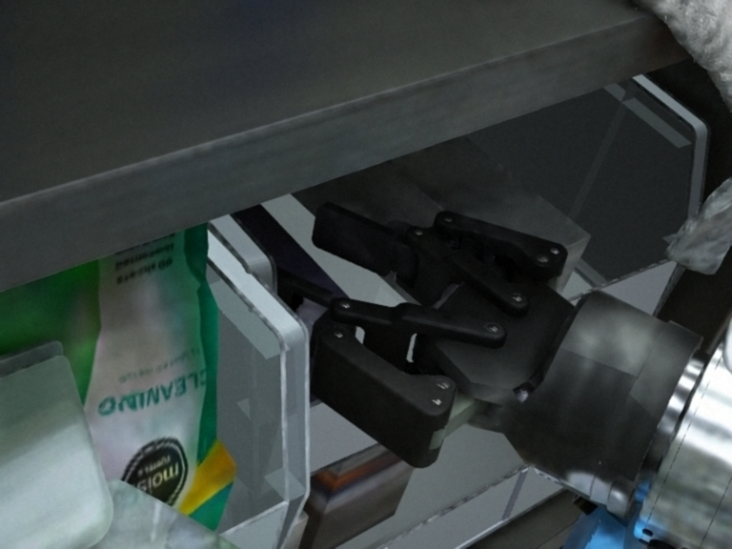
Report the depth value at the point at 375,488.
1. 14 centimetres 2. 67 centimetres 3. 145 centimetres 4. 31 centimetres
2. 67 centimetres
what is distance of the point at 500,429 to the camera
1. 34 centimetres 2. 24 centimetres 3. 49 centimetres 4. 16 centimetres
3. 49 centimetres
Report the point-to-point distance between the point at 54,17 and the point at 124,98.
1. 6 centimetres 2. 3 centimetres
2. 3 centimetres
Which lies at a shorter distance from the camera: the point at 688,75 or the point at 54,17?
1. the point at 54,17 2. the point at 688,75
1. the point at 54,17
Where along the depth axis is the point at 125,37, counting from the camera?
1. 70 centimetres 2. 47 centimetres 3. 32 centimetres
3. 32 centimetres
Compute the norm of the vector from the point at 125,37 to the point at 500,429.
1. 57 centimetres 2. 15 centimetres 3. 37 centimetres 4. 24 centimetres
4. 24 centimetres
What's the depth of the point at 151,221 in this frame?
1. 30 centimetres 2. 19 centimetres
1. 30 centimetres
